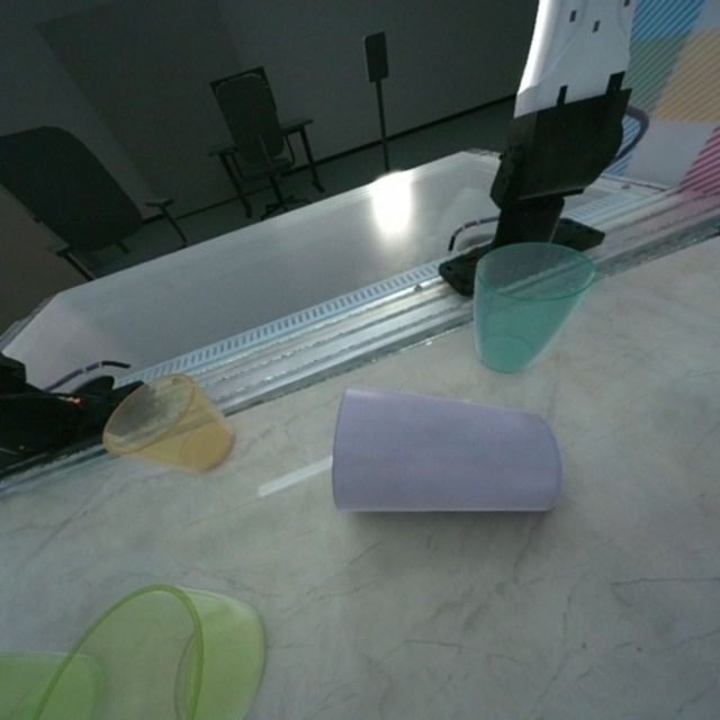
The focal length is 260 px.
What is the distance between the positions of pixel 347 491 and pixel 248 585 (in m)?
0.117

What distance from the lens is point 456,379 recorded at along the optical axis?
0.259 meters

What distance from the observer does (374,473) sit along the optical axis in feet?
0.483

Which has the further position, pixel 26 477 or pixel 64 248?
pixel 64 248

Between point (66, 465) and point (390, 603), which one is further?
point (66, 465)

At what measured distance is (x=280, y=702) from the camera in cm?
14.6

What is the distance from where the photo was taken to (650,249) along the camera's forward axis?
35.8 cm

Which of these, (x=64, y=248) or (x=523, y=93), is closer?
(x=523, y=93)

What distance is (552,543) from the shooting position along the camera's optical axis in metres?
0.166

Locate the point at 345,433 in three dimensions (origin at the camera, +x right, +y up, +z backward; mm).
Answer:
(-8, -44, -152)

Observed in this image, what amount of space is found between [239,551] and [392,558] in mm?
119

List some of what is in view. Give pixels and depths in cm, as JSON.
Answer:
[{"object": "orange cup", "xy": [179, 441], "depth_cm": 20.0}, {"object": "purple cup", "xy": [497, 469], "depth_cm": 14.4}, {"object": "teal cup", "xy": [534, 291], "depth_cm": 23.8}]

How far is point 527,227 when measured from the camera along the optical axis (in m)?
0.286

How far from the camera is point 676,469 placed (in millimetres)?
177

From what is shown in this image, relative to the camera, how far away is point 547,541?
167 millimetres

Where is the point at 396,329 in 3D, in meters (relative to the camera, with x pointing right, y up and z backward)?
(0.047, 0.039, -0.327)

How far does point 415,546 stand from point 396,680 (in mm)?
63

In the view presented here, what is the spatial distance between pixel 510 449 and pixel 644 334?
0.228 metres
